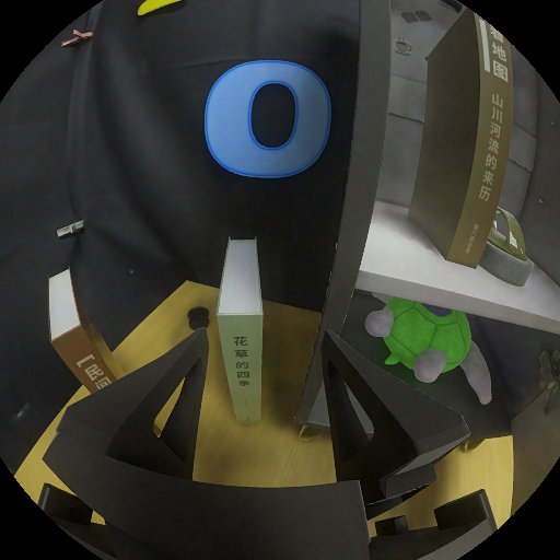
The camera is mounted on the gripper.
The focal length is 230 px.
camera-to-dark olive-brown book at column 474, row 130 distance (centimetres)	11.0
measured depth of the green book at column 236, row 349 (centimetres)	21.9
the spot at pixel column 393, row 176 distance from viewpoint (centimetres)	33.7
